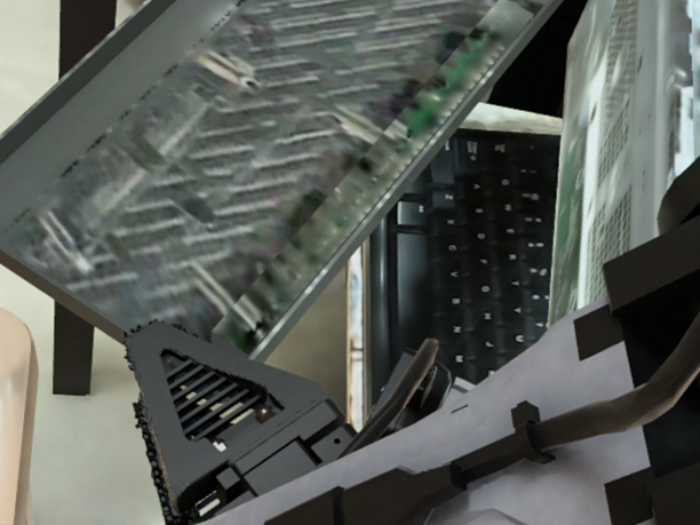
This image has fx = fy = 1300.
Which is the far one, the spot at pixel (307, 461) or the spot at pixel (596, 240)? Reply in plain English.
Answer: Farther: the spot at pixel (596, 240)
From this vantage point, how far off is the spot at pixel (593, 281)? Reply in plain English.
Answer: The camera is 60.6 cm from the spot at pixel (593, 281).
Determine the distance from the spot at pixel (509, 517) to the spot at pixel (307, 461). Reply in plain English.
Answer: Around 18.8 cm, point to point.
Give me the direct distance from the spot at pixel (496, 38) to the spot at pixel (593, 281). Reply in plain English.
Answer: The distance is about 12.9 cm.
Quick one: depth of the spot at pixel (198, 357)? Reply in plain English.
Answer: Around 49.3 cm.
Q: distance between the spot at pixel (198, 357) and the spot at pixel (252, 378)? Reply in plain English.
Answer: Somewhere around 2.5 cm.
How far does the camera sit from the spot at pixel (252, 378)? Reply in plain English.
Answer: Somewhere near 48.1 cm.
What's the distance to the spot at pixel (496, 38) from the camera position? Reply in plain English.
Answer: 63.8 cm from the camera.
